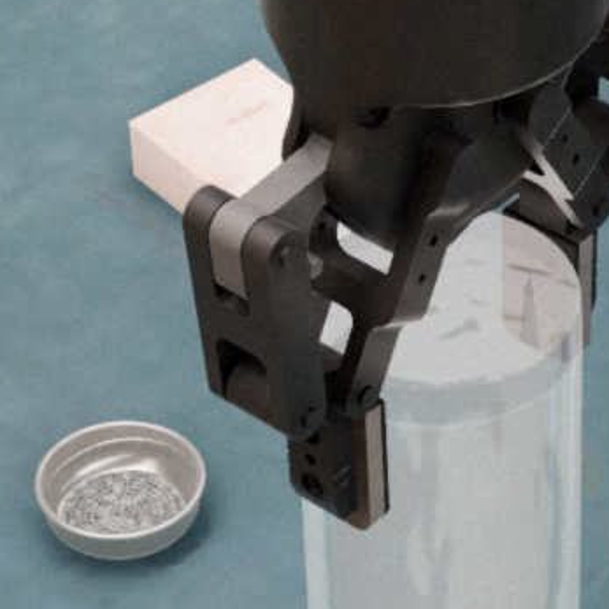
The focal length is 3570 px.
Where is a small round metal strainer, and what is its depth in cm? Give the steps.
Pixel: (127, 485)
Endpoints: (35, 490), (203, 490)
Size in the image = 203 − 35 = 168 px
Actual size ≈ 5.0 cm
Depth = focal length × actual size / size in the image = 3570 × 5.0 / 168 = 106.2 cm
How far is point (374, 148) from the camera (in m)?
0.748
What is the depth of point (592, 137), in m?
0.833
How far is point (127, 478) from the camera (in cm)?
109.3
